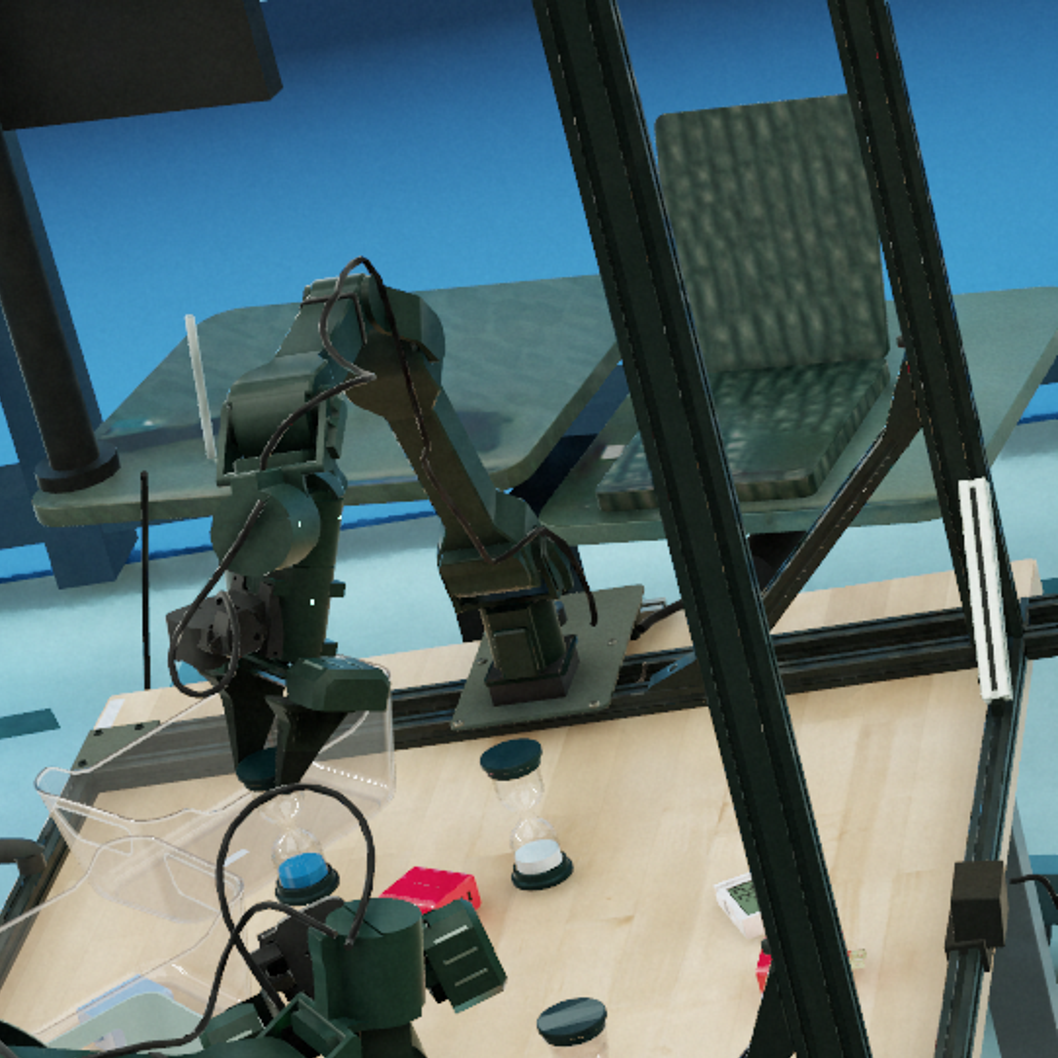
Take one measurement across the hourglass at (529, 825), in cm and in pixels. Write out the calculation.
True span ≈ 10.9 cm
Edge pixels: (507, 742), (546, 888)
Span in the image = √((546 − 507)² + (888 − 742)²) = 151 px
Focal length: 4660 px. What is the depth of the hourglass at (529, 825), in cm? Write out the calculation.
Distance from the camera = focal length × true span / span in the image = 4660 × 10.9 / 151 = 336.4 cm
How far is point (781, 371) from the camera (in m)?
4.215
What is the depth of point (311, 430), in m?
3.092
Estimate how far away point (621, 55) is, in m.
2.410
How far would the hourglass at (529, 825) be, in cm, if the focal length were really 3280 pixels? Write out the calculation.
Distance from the camera = focal length × true span / span in the image = 3280 × 10.9 / 151 = 236.8 cm
